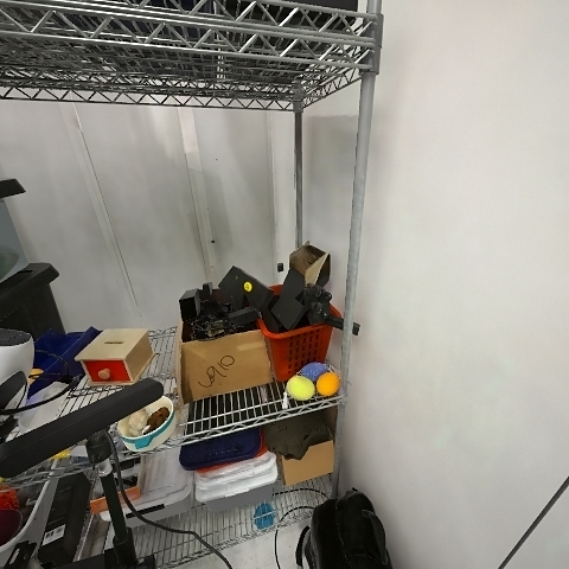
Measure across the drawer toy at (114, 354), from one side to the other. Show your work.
Actual span ≈ 18.5 cm
Opposite edges: (114, 329), (116, 385)
Apparent span = √((116 − 114)² + (385 − 329)²) = 56 px
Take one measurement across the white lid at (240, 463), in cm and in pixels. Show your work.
Actual span ≈ 27.2 cm
Opposite edges: (197, 476), (271, 455)
Apparent span = √((271 − 197)² + (476 − 455)²) = 77 px
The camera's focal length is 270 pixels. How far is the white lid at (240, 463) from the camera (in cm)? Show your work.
Distance = focal length × actual span / apparent span = 270 × 27.2 / 77 = 95.4 cm
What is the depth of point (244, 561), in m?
1.012
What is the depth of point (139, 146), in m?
1.251
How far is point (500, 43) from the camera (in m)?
0.333
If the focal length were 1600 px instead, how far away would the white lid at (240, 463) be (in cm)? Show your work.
Distance = focal length × actual span / apparent span = 1600 × 27.2 / 77 = 565.2 cm
